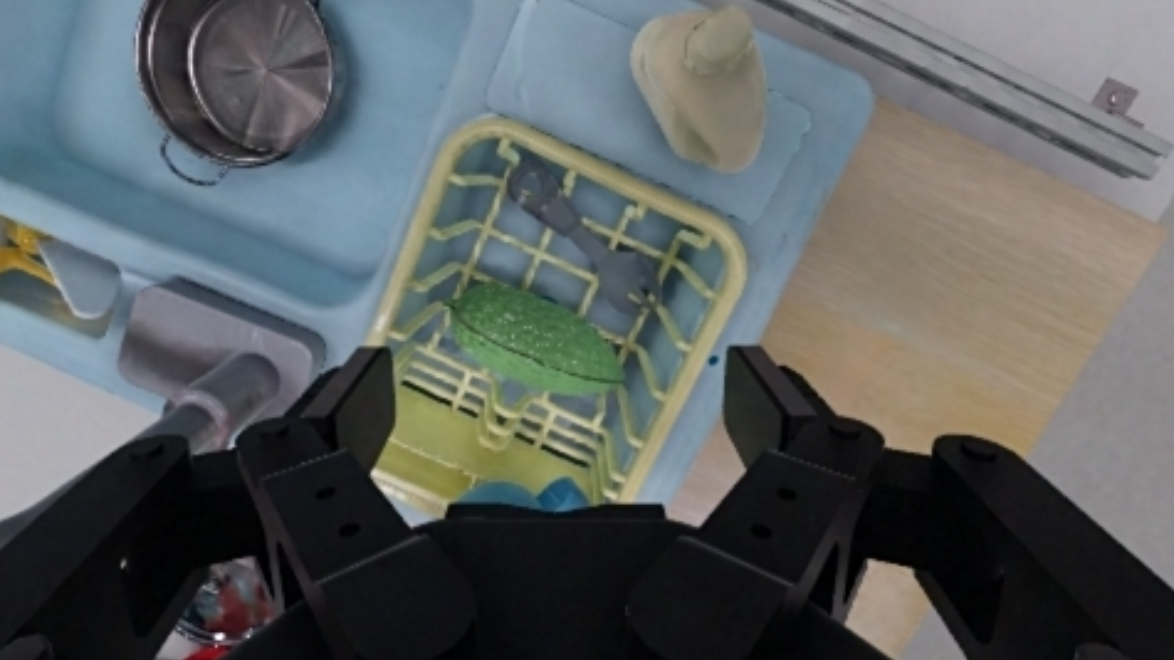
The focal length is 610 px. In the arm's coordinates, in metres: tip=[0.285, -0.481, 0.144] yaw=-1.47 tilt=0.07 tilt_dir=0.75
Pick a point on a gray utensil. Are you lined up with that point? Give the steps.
Gray utensil: pixel (624, 273)
Going straight down, the gripper lands at: (575, 250)
Error right in the image ≈ 0.026 m
Error up in the image ≈ -0.011 m
Image right, in the arm's axes = (cos(yaw), sin(yaw)) = (cos(-1.47), sin(-1.47)) = (0.101, -0.995)
Image up, in the arm's axes = (-sin(yaw), cos(yaw)) = (0.995, 0.101)
Move = error right × image right + error up × image up = 0.026 × (0.101, -0.995) + (-0.011) × (0.995, 0.101) = (-0.008, -0.027) m
New position = tip + move = (0.285, -0.481) + (-0.008, -0.027) = (0.277, -0.508) m
Distance to move = √((-0.008)² + (-0.027)²) = 0.028 m
Lined up (within 0.02 m)? 0.028 ≥ 0.02, so no
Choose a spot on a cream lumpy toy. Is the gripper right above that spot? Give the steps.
Cream lumpy toy: pixel (683, 82)
Going straight down, the gripper lands at: (575, 250)
Error right in the image ≈ 0.035 m
Error up in the image ≈ 0.073 m
Image right, in the arm's axes = (cos(yaw), sin(yaw)) = (cos(-1.47), sin(-1.47)) = (0.101, -0.995)
Image up, in the arm's axes = (-sin(yaw), cos(yaw)) = (0.995, 0.101)
Move = error right × image right + error up × image up = 0.035 × (0.101, -0.995) + 0.073 × (0.995, 0.101) = (0.076, -0.027) m
New position = tip + move = (0.285, -0.481) + (0.076, -0.027) = (0.361, -0.508) m
Distance to move = √(0.076² + (-0.027)²) = 0.081 m
Lined up (within 0.02 m)? 0.081 ≥ 0.02, so no
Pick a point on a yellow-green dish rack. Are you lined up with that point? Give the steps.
Yellow-green dish rack: pixel (433, 453)
Going straight down, the gripper lands at: (575, 250)
Error right in the image ≈ -0.065 m
Error up in the image ≈ -0.086 m
Image right, in the arm's axes = (cos(yaw), sin(yaw)) = (cos(-1.47), sin(-1.47)) = (0.101, -0.995)
Image up, in the arm's axes = (-sin(yaw), cos(yaw)) = (0.995, 0.101)
Move = error right × image right + error up × image up = -0.065 × (0.101, -0.995) + (-0.086) × (0.995, 0.101) = (-0.092, 0.056) m
New position = tip + move = (0.285, -0.481) + (-0.092, 0.056) = (0.193, -0.425) m
Distance to move = √((-0.092)² + 0.056²) = 0.108 m
Lined up (within 0.02 m)? 0.108 ≥ 0.02, so no
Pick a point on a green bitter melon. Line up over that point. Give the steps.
Green bitter melon: pixel (547, 330)
Going straight down, the gripper lands at: (575, 250)
Error right in the image ≈ -0.012 m
Error up in the image ≈ -0.032 m
Image right, in the arm's axes = (cos(yaw), sin(yaw)) = (cos(-1.47), sin(-1.47)) = (0.101, -0.995)
Image up, in the arm's axes = (-sin(yaw), cos(yaw)) = (0.995, 0.101)
Move = error right × image right + error up × image up = -0.012 × (0.101, -0.995) + (-0.032) × (0.995, 0.101) = (-0.033, 0.009) m
New position = tip + move = (0.285, -0.481) + (-0.033, 0.009) = (0.252, -0.472) m
Distance to move = √((-0.033)² + 0.009²) = 0.034 m
Lined up before the move (within 0.02 m)? 0.034 ≥ 0.02, so no
